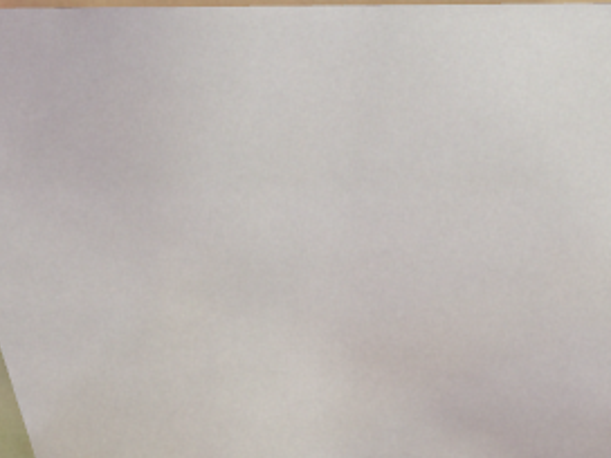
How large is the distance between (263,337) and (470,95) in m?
0.033

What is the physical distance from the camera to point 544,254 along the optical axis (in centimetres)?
7.2

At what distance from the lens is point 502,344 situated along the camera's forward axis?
0.077 metres

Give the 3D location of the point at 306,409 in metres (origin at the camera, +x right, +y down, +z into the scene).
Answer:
(0.000, 0.020, 0.084)

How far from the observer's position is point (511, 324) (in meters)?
0.075

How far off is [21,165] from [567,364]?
2.26 inches

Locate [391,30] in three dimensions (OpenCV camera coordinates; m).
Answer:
(0.008, -0.017, 0.065)

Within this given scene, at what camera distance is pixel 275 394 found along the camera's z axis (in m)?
0.083

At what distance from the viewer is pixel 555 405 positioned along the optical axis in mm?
79

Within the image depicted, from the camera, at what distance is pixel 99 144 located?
2.89 inches

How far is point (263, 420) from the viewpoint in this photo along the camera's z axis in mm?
85

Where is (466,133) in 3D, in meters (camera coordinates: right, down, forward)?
(0.015, -0.009, 0.068)

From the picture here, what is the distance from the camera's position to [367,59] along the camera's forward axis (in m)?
0.067

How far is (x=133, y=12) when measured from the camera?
6.8cm
